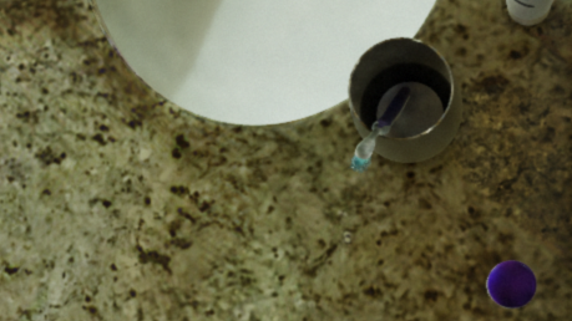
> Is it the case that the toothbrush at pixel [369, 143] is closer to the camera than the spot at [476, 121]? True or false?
true
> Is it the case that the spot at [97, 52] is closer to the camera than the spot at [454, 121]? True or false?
false
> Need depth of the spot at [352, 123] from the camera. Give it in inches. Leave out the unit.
37.7
